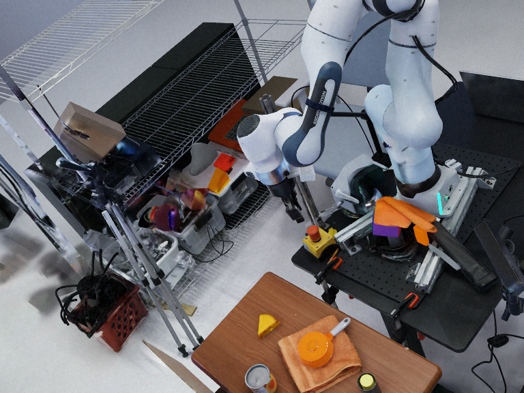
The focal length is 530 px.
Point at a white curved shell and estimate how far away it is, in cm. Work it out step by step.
Location: (362, 168)
Edges: (344, 207), (372, 160)
Apparent span = √((372 - 344)² + (207 - 160)²) = 55 px
Physical span ≈ 17.9 cm
Depth = focal length · physical span / apparent span = 530 · 17.9 / 55 = 172.5 cm
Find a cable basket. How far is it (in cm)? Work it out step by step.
Location: (105, 308)
Edges: (81, 279), (135, 330)
Apparent span = √((135 - 81)² + (330 - 279)²) = 74 px
Physical span ≈ 37.4 cm
Depth = focal length · physical span / apparent span = 530 · 37.4 / 74 = 267.9 cm
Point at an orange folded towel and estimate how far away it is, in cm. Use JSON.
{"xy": [309, 380], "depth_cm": 128.8}
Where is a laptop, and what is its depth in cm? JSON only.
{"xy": [482, 91], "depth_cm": 173.7}
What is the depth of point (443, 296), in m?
1.398
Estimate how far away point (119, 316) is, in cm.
255.2
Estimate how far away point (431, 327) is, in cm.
134.7
